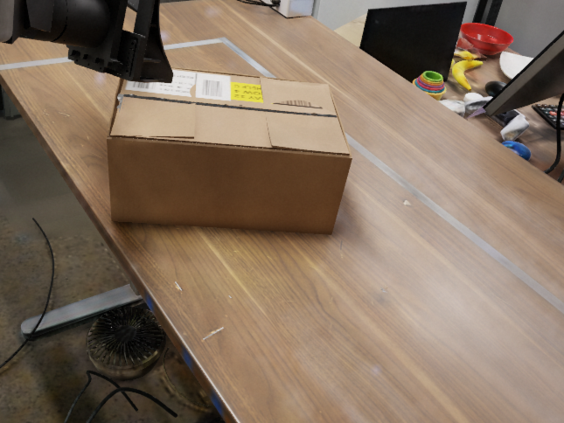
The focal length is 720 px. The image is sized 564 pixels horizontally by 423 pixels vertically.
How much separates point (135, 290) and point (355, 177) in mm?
1072

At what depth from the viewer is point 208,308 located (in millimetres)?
872

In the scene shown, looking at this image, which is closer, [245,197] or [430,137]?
[245,197]

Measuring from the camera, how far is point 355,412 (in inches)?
30.58

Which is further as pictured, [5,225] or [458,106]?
[5,225]

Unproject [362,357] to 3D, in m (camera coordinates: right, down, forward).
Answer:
(0.094, 0.170, 0.843)

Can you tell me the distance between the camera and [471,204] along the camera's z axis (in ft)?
3.728

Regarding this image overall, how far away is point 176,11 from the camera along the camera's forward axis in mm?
1598

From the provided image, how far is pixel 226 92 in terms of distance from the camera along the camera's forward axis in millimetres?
1036

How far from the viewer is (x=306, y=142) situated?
948 millimetres

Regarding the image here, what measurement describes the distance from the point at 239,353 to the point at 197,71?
1.509ft

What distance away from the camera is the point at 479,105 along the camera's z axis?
1.747 m

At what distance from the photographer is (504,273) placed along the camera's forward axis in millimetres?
1005

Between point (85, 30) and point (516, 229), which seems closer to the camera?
point (85, 30)

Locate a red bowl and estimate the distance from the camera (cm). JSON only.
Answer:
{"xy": [489, 44], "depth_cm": 203.6}

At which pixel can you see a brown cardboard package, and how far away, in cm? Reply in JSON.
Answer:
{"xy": [246, 169], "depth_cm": 94.0}

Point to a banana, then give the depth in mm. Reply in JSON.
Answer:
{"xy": [460, 71], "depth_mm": 1918}

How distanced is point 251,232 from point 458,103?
36.31 inches

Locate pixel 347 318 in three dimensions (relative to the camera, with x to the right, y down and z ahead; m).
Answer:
(0.081, 0.132, 0.891)

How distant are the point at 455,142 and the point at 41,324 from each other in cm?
121.4
